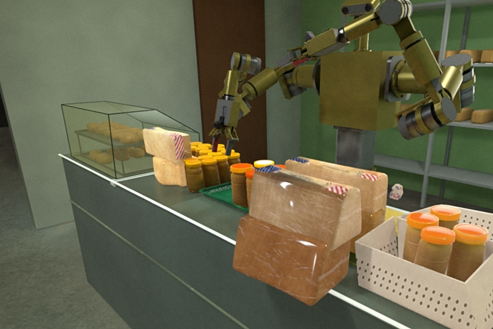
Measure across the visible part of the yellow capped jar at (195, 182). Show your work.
Physical size ≈ 9.7 cm
Opposite edges: (194, 167), (197, 192)
Size in pixels = √((197 − 194)² + (192 − 167)²) = 25 px
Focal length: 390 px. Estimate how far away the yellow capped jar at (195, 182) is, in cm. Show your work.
Distance from the camera = focal length × physical size / size in pixels = 390 × 9.7 / 25 = 151.3 cm
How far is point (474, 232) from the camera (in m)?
0.79
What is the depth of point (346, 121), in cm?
163.2
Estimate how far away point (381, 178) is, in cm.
98.8
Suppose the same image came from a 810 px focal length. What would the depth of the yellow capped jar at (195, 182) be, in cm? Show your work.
Distance from the camera = focal length × physical size / size in pixels = 810 × 9.7 / 25 = 314.3 cm
